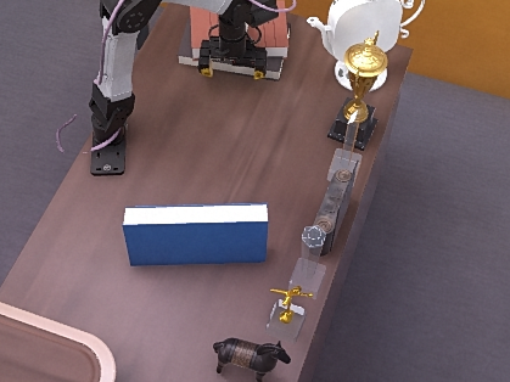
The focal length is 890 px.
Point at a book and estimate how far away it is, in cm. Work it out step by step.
Location: (161, 235)
Opposite edges: (124, 236), (267, 232)
Size in the image = √((267 − 124)² + (236 − 232)²) = 143 px
Real size ≈ 26.6 cm
Depth = focal length × real size / size in the image = 890 × 26.6 / 143 = 165.6 cm
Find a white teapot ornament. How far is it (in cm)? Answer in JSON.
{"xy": [379, 13], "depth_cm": 190.3}
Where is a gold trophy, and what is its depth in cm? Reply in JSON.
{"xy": [362, 59], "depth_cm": 176.6}
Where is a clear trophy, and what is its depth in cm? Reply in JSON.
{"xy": [306, 277], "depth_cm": 172.1}
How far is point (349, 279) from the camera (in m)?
2.461
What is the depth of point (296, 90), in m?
2.040
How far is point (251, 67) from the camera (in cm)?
202.0
